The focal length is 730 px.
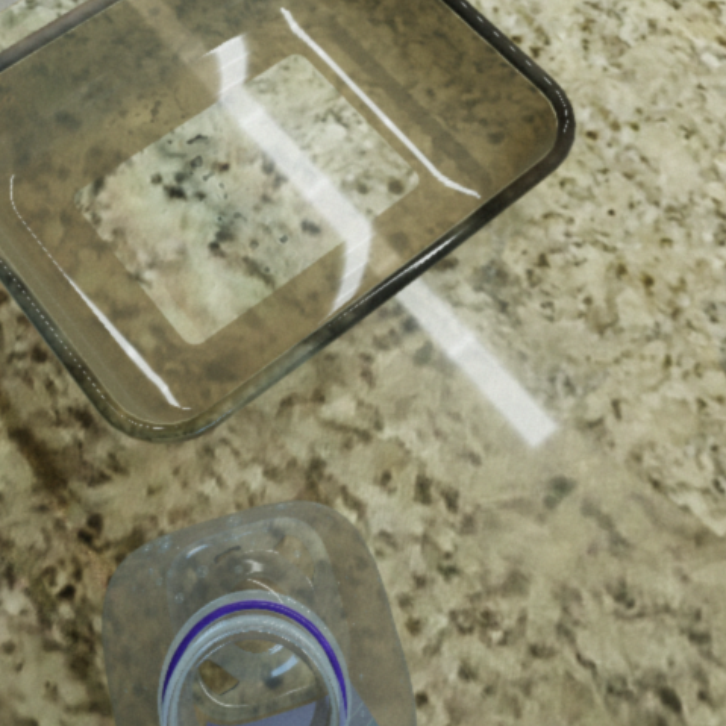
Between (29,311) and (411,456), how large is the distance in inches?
6.13

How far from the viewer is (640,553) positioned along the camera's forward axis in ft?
1.006

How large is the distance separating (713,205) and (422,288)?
0.456 feet

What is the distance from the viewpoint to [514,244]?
330mm

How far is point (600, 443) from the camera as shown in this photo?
0.314m

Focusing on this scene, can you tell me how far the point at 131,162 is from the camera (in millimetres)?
314

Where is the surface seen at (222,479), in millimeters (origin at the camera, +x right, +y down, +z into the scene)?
(-57, 44, 290)

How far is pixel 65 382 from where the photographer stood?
28.9 centimetres

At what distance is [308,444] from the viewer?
0.298 metres

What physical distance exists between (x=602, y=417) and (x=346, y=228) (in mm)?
130

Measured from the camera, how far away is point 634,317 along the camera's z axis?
32.9cm

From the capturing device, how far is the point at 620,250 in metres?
0.336

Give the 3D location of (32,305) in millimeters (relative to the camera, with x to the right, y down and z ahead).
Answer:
(-114, -20, 238)

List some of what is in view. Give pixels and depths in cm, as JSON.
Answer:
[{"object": "glass dish", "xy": [253, 6], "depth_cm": 33.3}]

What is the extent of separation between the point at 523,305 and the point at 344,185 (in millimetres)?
93
